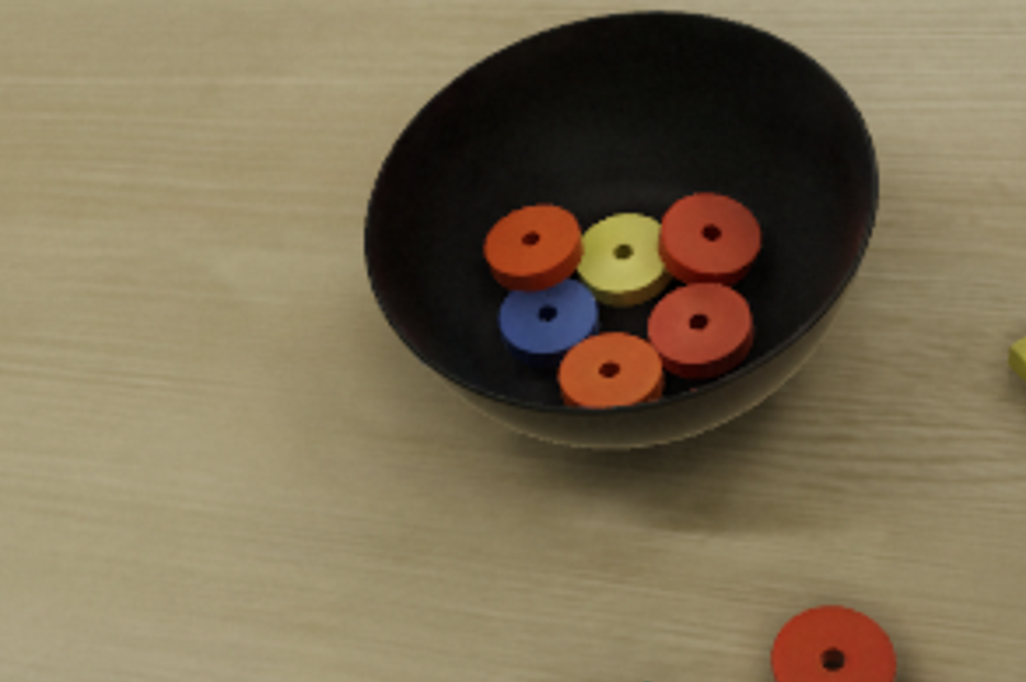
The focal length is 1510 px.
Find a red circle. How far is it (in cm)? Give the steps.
Location: (688, 250)
Endpoints: (658, 239), (759, 239)
Size in pixels = 759 - 658 = 101 px
Physical size ≈ 3.6 cm
Distance from the camera = focal length · physical size / size in pixels = 1510 · 3.6 / 101 = 53.8 cm
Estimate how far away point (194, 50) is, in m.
0.709
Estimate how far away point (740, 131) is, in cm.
55.7
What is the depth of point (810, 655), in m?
0.465
